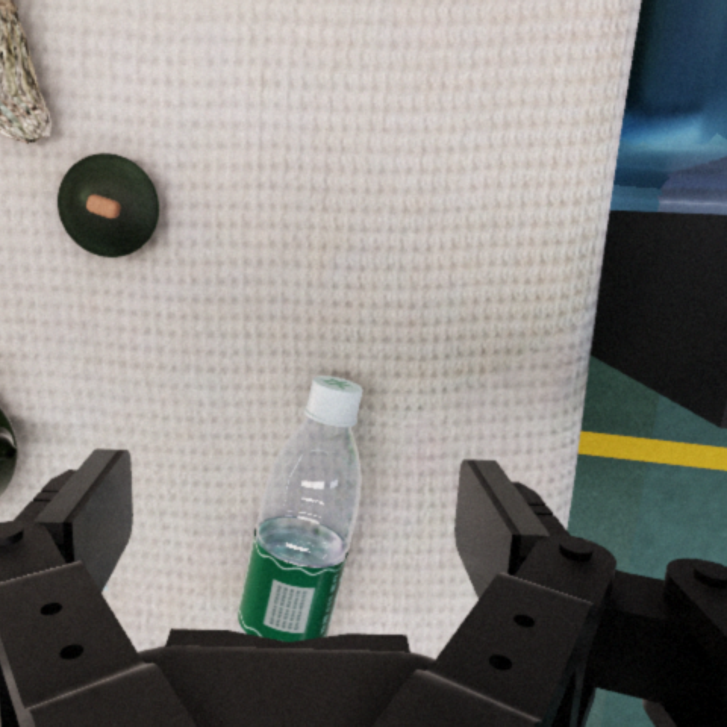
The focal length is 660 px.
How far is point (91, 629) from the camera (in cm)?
7.5
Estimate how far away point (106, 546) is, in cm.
13.2
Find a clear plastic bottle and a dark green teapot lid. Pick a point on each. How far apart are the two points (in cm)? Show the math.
Clear plastic bottle: pixel (285, 603), depth ≈ 40.7 cm
Dark green teapot lid: pixel (106, 205), depth ≈ 38.5 cm
Difference in the image plane ≈ 26.0 cm
Depth difference = 40.7 - 38.5 = 2.2 cm
Straight-line distance = √(difference in the image plane² + depth difference²) = √(26.0² + 2.2²) = 26.1 cm
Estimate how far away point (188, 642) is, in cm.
8.4
